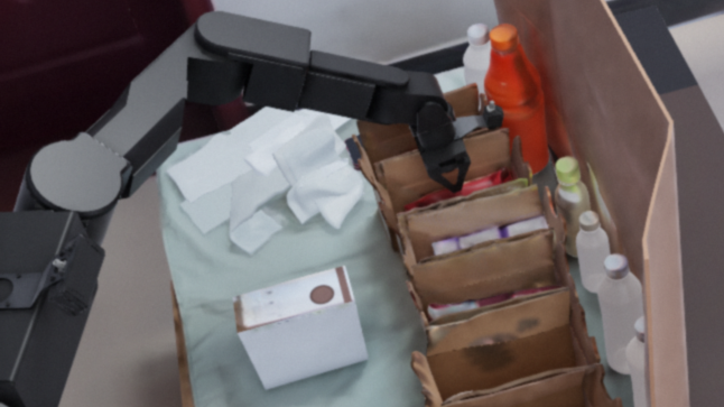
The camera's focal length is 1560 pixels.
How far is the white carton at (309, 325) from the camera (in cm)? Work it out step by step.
Physical size ≈ 17.6 cm
Endpoints: (243, 345), (357, 312)
Size in pixels = √((357 - 243)² + (345 - 312)²) = 119 px
Distance = focal length × physical size / size in pixels = 1560 × 17.6 / 119 = 230.7 cm
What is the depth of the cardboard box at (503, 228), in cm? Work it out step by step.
Physical size ≈ 24.7 cm
Endpoints: (404, 245), (564, 219)
Size in pixels = √((564 - 404)² + (245 - 219)²) = 162 px
Distance = focal length × physical size / size in pixels = 1560 × 24.7 / 162 = 237.9 cm
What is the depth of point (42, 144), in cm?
371.3
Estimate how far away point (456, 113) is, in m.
2.563
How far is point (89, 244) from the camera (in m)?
1.775
